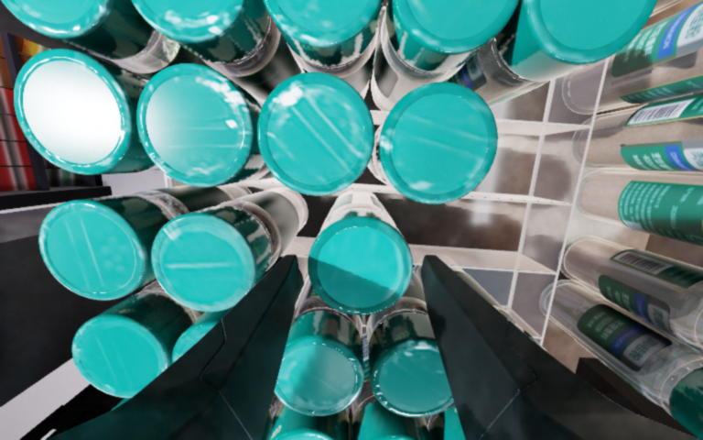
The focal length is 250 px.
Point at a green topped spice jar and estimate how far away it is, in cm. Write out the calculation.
Position in the image: (86, 136)
Edge pixels: (85, 54), (89, 175)
Size in the image = √((89 - 85)² + (175 - 54)²) = 121 px
Physical size ≈ 4.0 cm
Distance = focal length × physical size / size in the image = 250 × 4.0 / 121 = 8.3 cm
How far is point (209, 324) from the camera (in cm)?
10.3
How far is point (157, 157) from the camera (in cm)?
9.0
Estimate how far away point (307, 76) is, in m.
0.083
